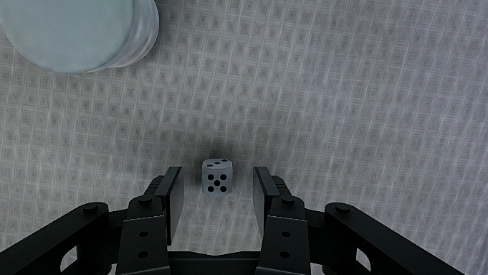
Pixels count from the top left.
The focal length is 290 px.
Width across the white die, please.
1.6 centimeters
Guess how far the white die is from the lens.
15.4 centimeters
